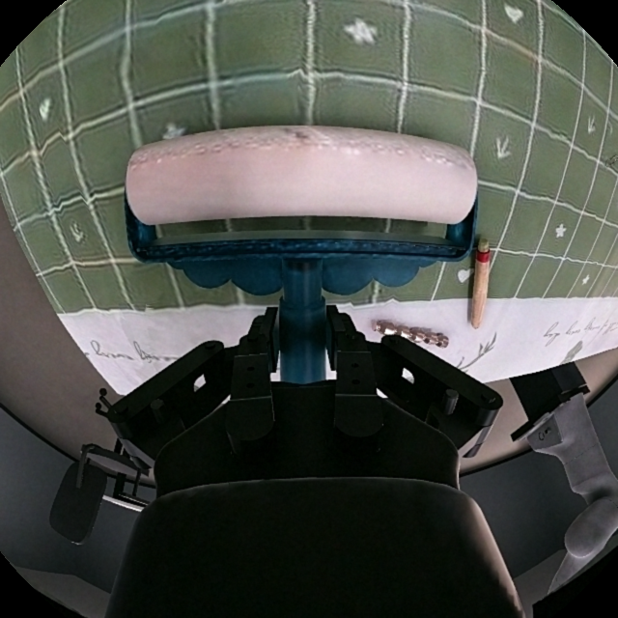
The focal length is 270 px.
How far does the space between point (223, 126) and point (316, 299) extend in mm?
105

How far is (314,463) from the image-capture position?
5.8cm

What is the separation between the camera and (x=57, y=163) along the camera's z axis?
10.5 centimetres

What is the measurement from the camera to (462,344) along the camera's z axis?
0.797 feet

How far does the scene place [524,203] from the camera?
14.0cm

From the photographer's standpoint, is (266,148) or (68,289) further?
(68,289)

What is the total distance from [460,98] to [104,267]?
0.861ft

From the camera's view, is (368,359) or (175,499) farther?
(368,359)

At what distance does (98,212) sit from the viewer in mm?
135

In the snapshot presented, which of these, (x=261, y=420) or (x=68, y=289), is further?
(x=68, y=289)

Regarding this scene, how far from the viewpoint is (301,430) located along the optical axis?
2.69 inches

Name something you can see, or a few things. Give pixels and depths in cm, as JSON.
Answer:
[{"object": "wooden stick", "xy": [480, 267], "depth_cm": 16.9}, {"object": "lint roller", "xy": [379, 181], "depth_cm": 9.8}]

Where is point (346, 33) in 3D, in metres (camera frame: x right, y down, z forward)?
(0.018, -0.133, 0.081)

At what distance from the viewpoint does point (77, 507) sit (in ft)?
2.824

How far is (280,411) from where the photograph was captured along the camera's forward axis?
0.247 ft

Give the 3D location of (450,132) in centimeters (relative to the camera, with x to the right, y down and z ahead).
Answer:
(8.0, -10.0, 11.6)

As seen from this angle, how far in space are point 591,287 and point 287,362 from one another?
356 millimetres
